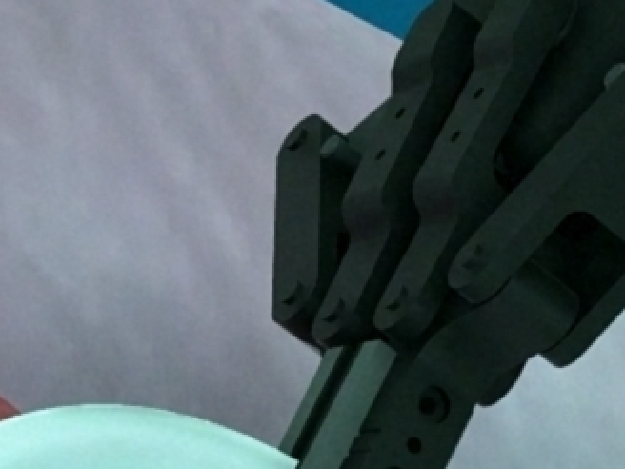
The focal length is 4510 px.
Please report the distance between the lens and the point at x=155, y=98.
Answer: 107.9 cm.
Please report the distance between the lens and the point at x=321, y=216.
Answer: 80.5 cm.
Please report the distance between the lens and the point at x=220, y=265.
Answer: 106.1 cm.
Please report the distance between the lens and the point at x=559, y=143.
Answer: 74.7 cm.
